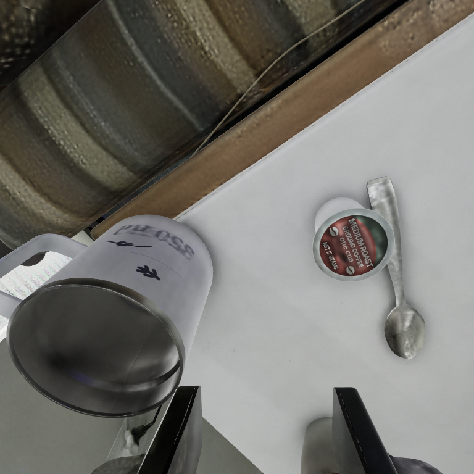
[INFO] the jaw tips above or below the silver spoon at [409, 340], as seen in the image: below
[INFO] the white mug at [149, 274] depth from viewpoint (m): 0.17
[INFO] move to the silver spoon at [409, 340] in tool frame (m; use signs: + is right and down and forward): 0.12, 0.05, 0.17
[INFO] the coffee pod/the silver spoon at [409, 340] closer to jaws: coffee pod
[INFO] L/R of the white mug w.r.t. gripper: left
